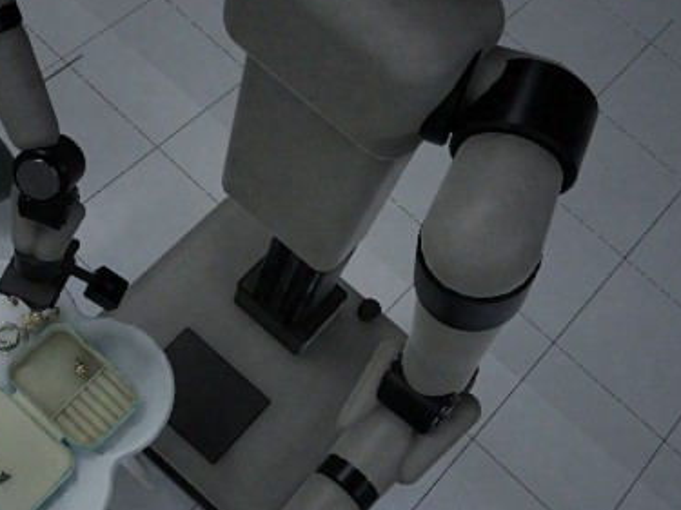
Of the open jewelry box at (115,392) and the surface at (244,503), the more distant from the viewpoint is the surface at (244,503).
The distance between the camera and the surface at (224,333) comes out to 1.46 meters.
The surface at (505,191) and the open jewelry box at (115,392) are 0.70 meters apart.
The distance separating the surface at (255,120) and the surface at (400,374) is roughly 0.28 meters.
